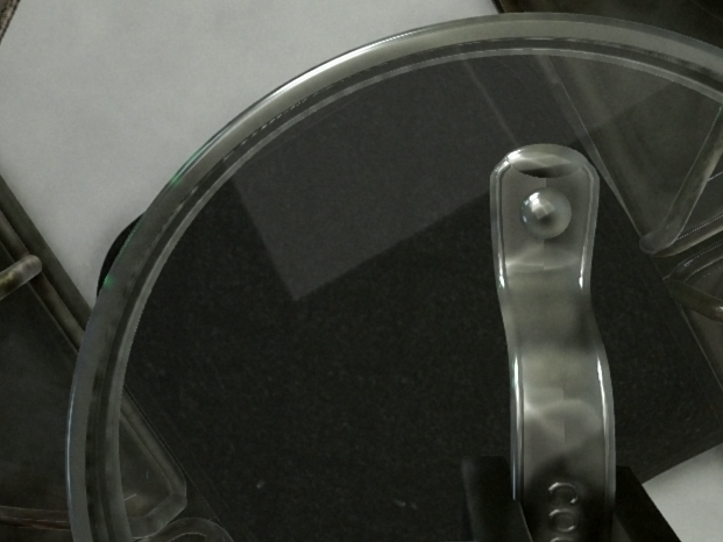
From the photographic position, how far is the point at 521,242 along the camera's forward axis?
0.168 m

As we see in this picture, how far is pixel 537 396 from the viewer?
147 millimetres

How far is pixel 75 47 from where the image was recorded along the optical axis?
12.92 inches

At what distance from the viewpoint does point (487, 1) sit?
1.067 ft

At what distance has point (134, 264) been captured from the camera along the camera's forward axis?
176 mm

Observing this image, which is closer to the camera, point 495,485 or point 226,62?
point 495,485

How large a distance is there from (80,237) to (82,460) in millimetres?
171

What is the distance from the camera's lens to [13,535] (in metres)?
0.389

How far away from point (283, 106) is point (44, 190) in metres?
0.192

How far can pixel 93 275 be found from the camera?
1.136 feet

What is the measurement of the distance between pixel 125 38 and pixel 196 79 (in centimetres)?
2.6

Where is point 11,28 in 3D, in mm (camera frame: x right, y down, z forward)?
(-113, -78, 327)

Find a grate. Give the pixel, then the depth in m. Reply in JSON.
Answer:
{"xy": [43, 289], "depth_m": 0.339}

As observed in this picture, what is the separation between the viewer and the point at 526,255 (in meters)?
0.168

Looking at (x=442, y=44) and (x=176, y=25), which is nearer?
(x=442, y=44)

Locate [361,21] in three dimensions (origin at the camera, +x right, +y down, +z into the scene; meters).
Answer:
(0.000, -0.081, 0.327)

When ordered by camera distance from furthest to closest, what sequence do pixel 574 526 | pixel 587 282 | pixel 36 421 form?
1. pixel 36 421
2. pixel 587 282
3. pixel 574 526

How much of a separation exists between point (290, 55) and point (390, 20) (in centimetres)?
3.4
